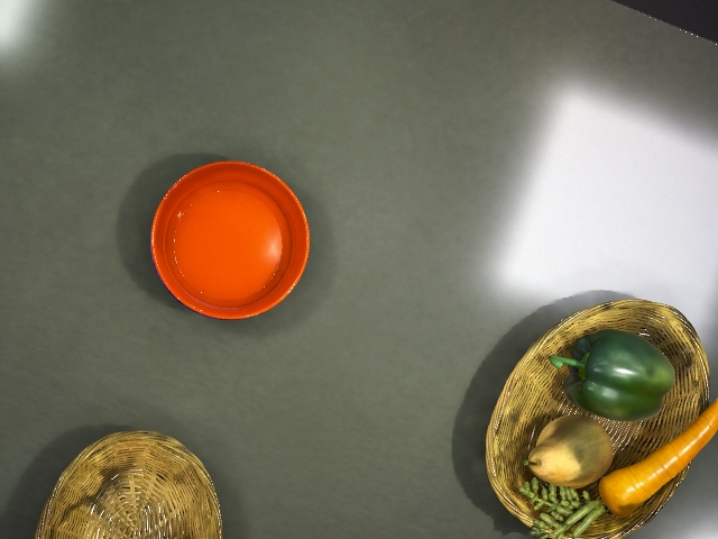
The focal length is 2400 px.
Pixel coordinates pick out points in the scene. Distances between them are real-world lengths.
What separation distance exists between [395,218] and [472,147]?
9.6cm

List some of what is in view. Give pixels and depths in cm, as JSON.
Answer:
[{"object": "orange bowl", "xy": [232, 263], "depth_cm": 214.2}, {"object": "dark green pepper", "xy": [611, 361], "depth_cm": 208.4}]

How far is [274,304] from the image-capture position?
2100mm

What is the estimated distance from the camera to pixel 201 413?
214.1cm

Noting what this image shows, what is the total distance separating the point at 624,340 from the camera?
2097 mm

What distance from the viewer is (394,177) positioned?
2.17 metres

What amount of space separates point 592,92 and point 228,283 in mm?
377

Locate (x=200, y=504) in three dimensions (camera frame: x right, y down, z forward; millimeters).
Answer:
(-138, 205, 2096)

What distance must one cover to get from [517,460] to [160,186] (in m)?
0.40

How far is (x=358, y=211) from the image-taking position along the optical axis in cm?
217.0

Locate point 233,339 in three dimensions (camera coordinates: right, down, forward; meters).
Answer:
(-0.112, 0.063, 2.150)

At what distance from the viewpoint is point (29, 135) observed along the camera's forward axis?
7.075ft

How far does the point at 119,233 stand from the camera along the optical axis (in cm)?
215.3

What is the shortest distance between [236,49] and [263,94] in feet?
0.16

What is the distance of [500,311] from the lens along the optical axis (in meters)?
2.17
